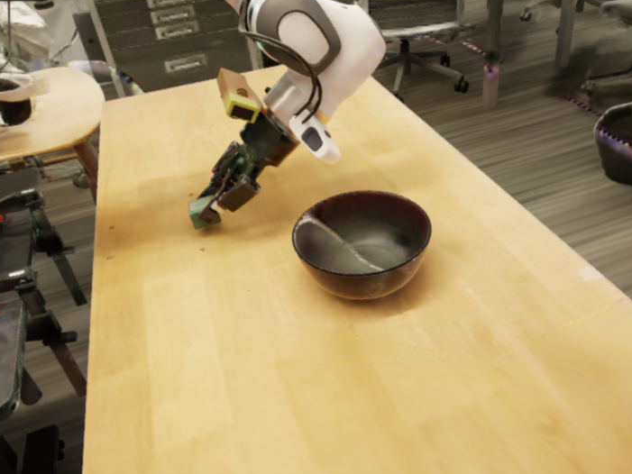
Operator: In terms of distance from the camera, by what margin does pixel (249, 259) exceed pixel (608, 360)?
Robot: About 20.6 cm.
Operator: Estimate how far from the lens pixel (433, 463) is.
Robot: About 50.5 cm.
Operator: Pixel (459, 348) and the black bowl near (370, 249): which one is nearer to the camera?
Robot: Pixel (459, 348).
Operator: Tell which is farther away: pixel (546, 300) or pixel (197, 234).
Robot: Pixel (197, 234).
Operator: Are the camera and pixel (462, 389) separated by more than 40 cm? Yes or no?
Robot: Yes.
